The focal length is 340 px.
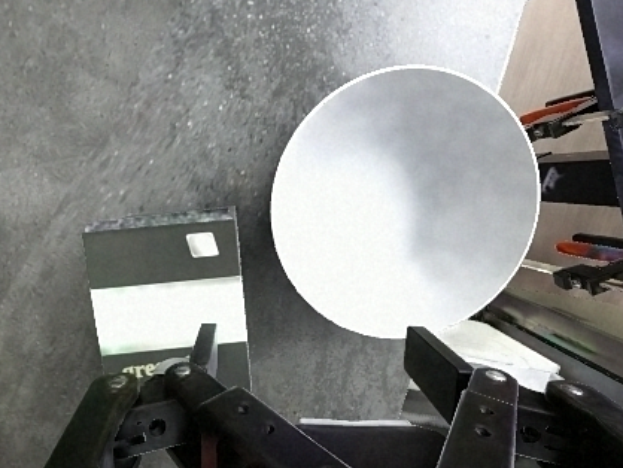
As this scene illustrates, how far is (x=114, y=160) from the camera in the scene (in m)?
0.233

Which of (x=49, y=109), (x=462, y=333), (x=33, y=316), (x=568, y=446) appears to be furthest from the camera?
(x=462, y=333)

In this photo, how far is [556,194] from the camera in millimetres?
634

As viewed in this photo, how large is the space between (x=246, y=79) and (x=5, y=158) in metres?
0.196

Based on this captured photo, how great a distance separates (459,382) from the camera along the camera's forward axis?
0.129 metres

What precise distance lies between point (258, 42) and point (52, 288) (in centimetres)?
25.5

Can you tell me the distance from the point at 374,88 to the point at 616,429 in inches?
7.75

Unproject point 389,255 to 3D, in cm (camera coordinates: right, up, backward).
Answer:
(5.6, -1.6, -29.8)

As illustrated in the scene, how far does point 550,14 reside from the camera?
1248 mm

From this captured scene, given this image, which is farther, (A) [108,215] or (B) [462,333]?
(B) [462,333]

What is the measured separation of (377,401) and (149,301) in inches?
9.28

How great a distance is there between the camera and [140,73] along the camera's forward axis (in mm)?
229

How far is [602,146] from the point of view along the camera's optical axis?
1379mm

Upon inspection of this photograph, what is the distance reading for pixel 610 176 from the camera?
0.548 meters

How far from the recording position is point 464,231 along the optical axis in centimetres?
28.6

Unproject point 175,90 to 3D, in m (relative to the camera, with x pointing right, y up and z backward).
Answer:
(-0.108, 0.111, -0.237)

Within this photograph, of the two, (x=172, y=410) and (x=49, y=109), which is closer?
(x=172, y=410)
